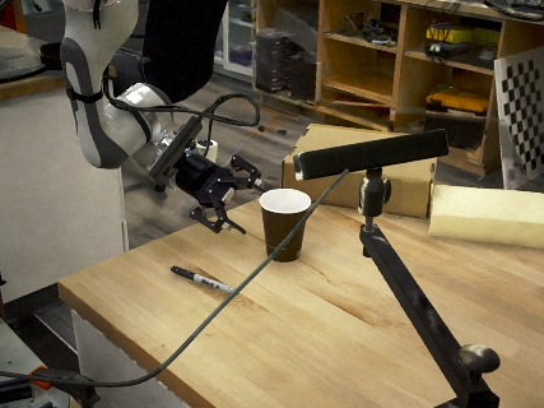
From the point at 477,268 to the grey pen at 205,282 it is 0.471m.
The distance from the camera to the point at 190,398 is 0.887m.
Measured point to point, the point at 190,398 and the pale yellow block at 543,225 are 0.711m apart.
